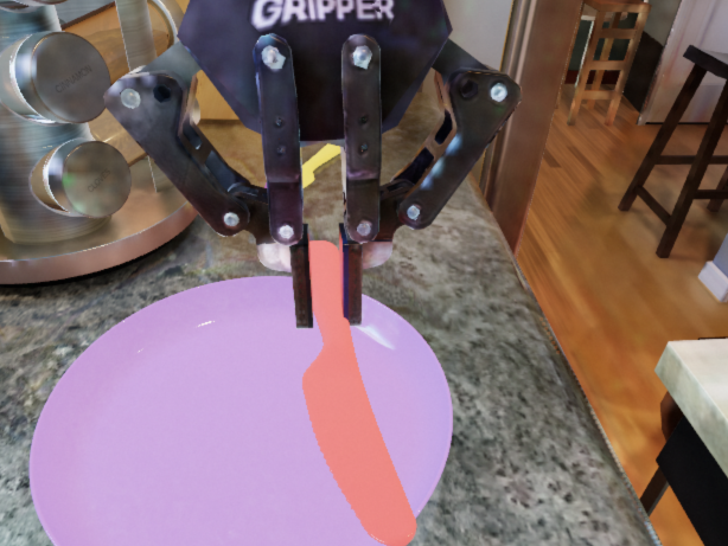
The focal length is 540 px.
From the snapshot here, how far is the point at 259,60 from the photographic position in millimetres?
161

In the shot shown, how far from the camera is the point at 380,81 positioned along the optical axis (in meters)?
0.167

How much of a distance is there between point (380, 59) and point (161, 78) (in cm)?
6.6

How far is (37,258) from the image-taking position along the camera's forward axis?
324 millimetres

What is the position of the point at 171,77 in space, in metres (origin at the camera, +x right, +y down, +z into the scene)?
(-0.058, -0.059, 0.165)

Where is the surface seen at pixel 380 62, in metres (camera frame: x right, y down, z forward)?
(0.005, -0.064, 0.165)

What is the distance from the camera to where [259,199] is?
194mm

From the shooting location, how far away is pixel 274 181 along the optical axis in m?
0.182

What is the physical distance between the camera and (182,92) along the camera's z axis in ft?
0.549

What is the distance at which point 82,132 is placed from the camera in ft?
1.061

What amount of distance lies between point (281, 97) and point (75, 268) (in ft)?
0.766

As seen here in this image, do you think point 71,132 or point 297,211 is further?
point 71,132

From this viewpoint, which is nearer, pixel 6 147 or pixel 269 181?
pixel 269 181

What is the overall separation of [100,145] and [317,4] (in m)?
0.204

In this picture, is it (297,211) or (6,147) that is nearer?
(297,211)

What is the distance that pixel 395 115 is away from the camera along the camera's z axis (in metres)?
0.182

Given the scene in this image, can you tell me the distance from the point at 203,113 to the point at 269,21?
431 millimetres
